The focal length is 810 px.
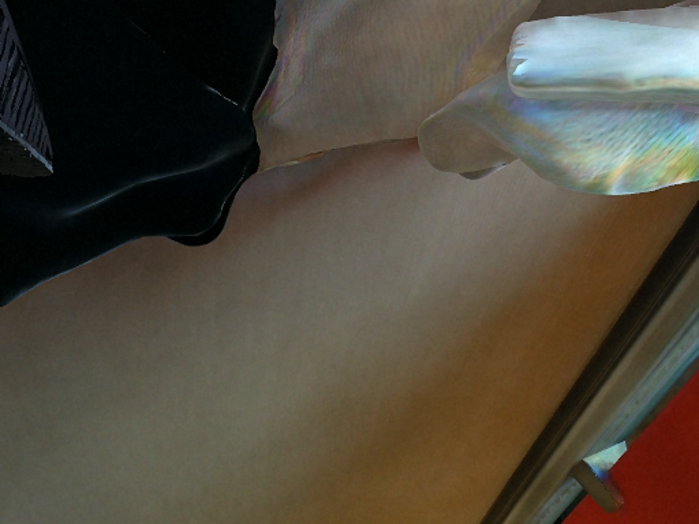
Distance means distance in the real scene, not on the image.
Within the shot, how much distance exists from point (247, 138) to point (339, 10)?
58 mm

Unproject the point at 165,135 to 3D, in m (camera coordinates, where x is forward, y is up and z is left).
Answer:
(0.262, 0.041, 0.060)

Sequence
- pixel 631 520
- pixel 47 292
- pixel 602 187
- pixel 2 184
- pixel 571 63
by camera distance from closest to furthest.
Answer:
1. pixel 2 184
2. pixel 571 63
3. pixel 602 187
4. pixel 47 292
5. pixel 631 520

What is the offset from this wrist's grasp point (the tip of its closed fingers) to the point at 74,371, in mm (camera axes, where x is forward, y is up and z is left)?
(306, -46, 99)

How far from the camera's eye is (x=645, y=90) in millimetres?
262

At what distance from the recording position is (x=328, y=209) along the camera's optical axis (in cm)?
48.5

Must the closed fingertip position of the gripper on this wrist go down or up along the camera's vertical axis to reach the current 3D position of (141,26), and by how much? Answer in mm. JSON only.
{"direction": "up", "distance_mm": 97}

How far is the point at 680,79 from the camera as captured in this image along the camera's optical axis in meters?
0.260

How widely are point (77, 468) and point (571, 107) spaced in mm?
474

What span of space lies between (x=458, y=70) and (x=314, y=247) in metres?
0.203

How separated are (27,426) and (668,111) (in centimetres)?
43.6

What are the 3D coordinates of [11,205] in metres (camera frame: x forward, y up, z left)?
(0.237, 0.017, 0.100)

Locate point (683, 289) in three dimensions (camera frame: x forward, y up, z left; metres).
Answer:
(0.764, -0.027, -0.317)

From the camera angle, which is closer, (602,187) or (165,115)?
(165,115)

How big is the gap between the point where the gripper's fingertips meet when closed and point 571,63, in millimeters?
175

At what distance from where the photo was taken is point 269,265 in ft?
1.653

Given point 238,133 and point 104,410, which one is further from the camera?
point 104,410

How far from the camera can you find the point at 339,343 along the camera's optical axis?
62.2 centimetres

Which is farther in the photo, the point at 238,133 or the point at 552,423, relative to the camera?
the point at 552,423

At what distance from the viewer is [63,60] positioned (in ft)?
0.740

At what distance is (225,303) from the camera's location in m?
0.515

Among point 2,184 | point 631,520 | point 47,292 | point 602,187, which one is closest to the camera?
point 2,184

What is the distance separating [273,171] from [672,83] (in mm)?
230

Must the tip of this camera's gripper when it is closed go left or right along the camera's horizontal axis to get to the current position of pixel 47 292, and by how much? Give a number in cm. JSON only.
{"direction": "left", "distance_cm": 9.1}

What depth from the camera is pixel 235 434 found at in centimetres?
66.7

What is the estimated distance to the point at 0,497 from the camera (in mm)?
582

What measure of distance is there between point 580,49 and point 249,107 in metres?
0.149
